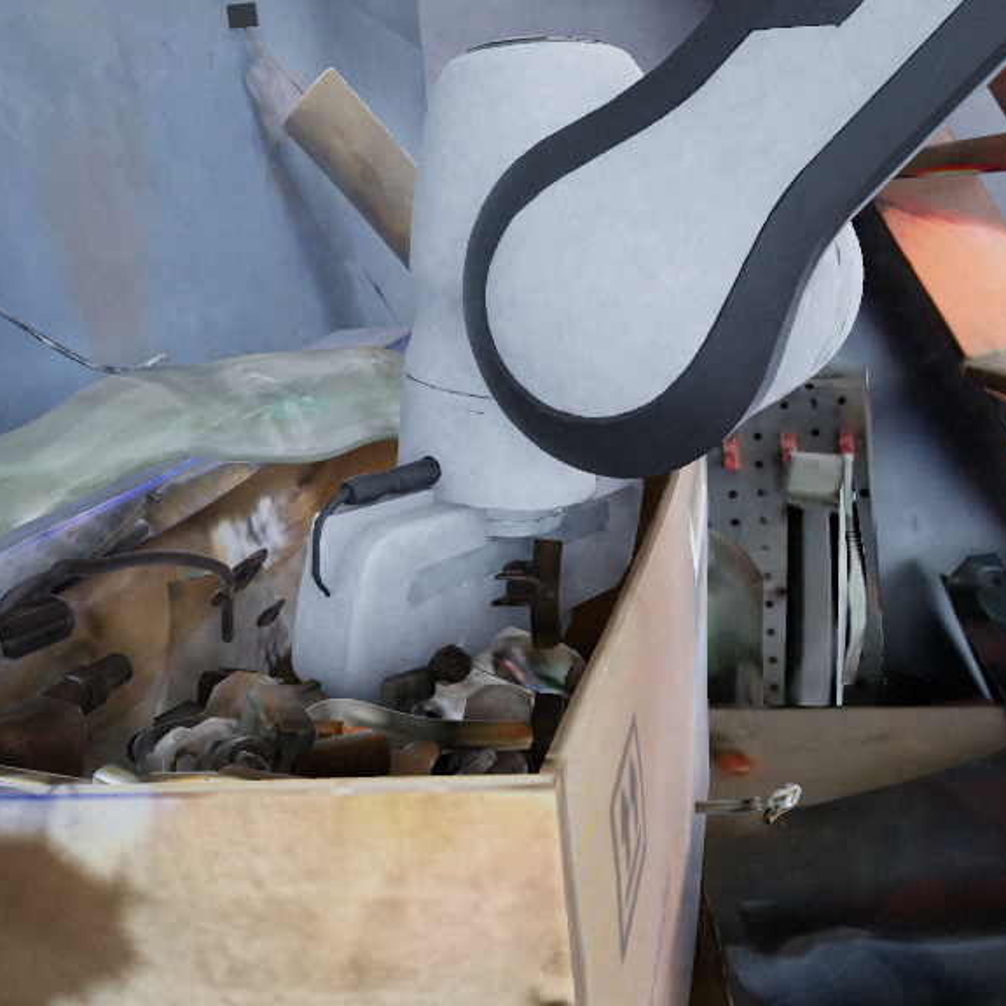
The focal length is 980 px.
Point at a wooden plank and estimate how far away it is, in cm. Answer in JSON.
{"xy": [386, 175], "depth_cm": 79.9}
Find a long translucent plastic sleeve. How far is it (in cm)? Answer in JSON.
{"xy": [2, 482], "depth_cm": 34.0}
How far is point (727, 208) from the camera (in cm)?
24.7
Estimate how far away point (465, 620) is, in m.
0.419
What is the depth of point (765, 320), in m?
0.257
